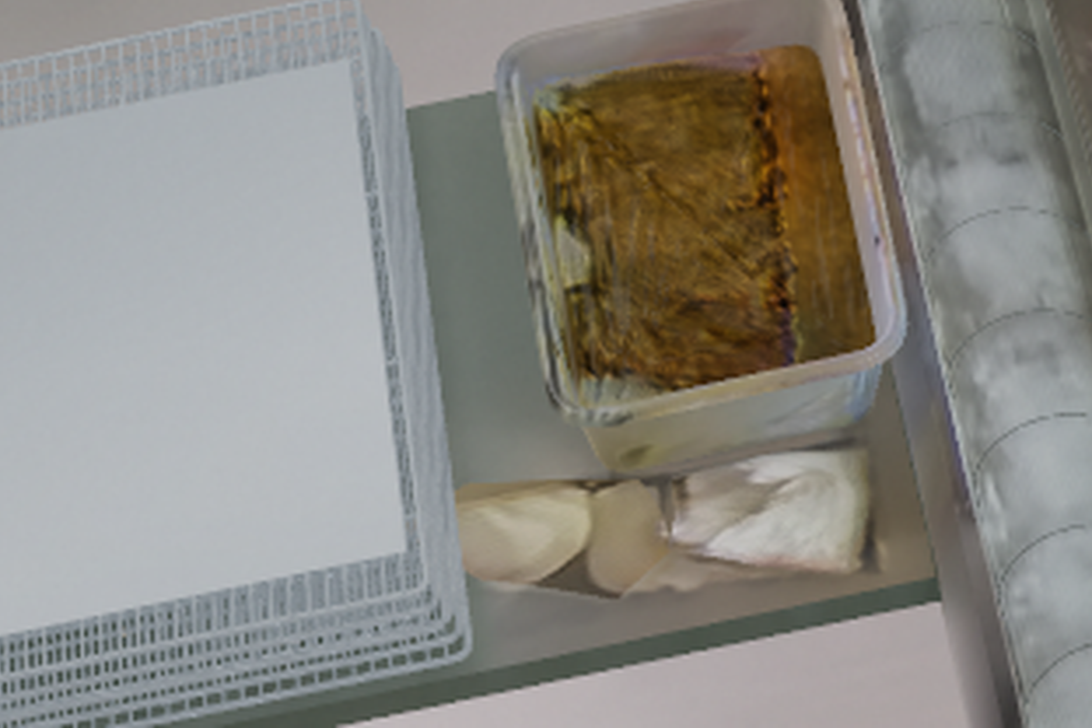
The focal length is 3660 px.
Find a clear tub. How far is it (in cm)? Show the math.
Position in the image: (845, 404)
Edge pixels: (525, 262), (881, 191)
Apparent size = √((881 − 525)² + (262 − 191)²) = 363 px
Real size ≈ 27.8 cm
Depth = focal length × real size ÷ apparent size = 3660 × 27.8 ÷ 363 = 280.3 cm
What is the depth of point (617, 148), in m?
2.903
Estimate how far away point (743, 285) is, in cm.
282.3
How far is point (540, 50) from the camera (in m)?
2.940
